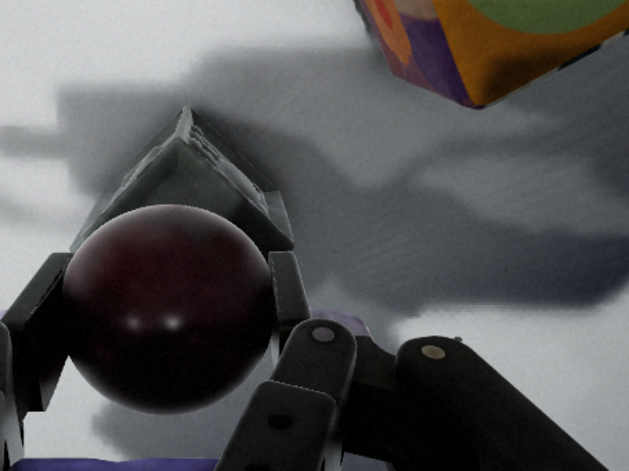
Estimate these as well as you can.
Find the real distance, not the image one, between the dark red ball at (166,286) and the point at (100,194). Measure in cm.
Answer:
12.1cm
Depth of the dark red ball at (166,286) from the viewer? Measure in cm.
Answer:
10.8cm
Which is further into the scene, the point at (549,221) or the point at (317,22)?
Answer:
the point at (549,221)
In this picture, how far from the camera is the point at (100,194)? Measure in cm.
Answer:
21.1cm
How do the point at (570,91) and the point at (136,44) compare, which is closer to the camera?
Answer:
the point at (136,44)
At what distance from the camera does the point at (416,321) appear? Measure in cm.
Answer:
26.6cm
If I'm looking through this camera, how far away is the point at (557,286)? Measure in cm.
Answer:
27.0cm
